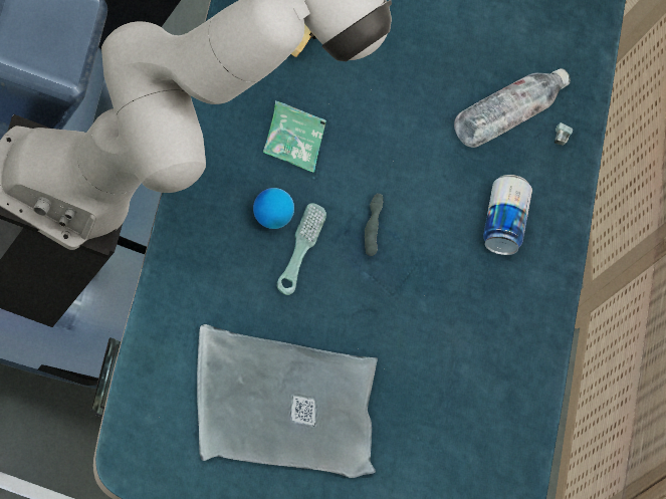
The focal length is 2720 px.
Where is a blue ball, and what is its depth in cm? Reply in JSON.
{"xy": [270, 207], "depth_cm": 423.2}
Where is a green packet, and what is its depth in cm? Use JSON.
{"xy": [292, 123], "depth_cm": 437.0}
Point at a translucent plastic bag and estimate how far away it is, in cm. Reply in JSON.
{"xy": [275, 408], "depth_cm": 412.9}
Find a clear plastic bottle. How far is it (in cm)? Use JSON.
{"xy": [485, 116], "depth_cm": 445.2}
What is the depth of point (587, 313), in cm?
520.4
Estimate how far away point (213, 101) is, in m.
3.794
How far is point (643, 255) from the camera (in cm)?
503.2
